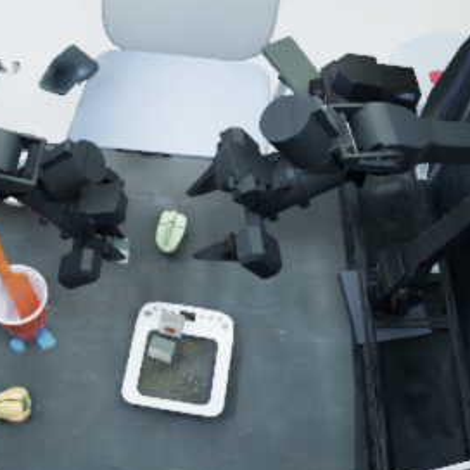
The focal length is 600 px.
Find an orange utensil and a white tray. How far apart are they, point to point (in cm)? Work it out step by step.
Orange utensil: at (30, 299), depth ≈ 90.0 cm
White tray: at (175, 387), depth ≈ 85.6 cm
Offset across the image ≈ 26.0 cm
Depth offset = 90.0 - 85.6 = 4.4 cm
Straight-line distance = √(offset across the image² + depth offset²) = √(26.0² + 4.4²) = 26.4 cm
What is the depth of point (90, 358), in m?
0.909
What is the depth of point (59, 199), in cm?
76.8
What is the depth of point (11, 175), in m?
0.711
